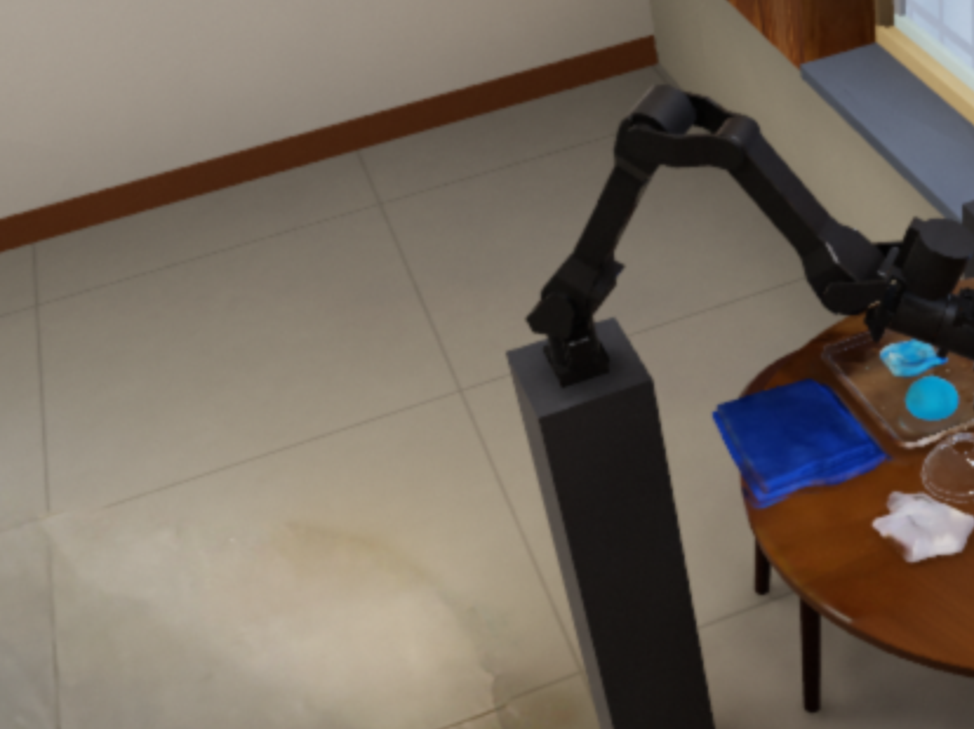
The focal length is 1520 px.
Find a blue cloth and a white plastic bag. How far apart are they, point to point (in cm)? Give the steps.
Blue cloth: at (763, 438), depth: about 162.8 cm
White plastic bag: at (928, 534), depth: about 149.1 cm
Offset across the image: about 17.9 cm
Depth offset = 162.8 - 149.1 = 13.7 cm
Straight-line distance = sqrt(offset across the image^2 + depth offset^2) = sqrt(17.9^2 + 13.7^2) = 22.5 cm
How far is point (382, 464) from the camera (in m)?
2.877
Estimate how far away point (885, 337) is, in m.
1.755
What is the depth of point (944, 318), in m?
1.514
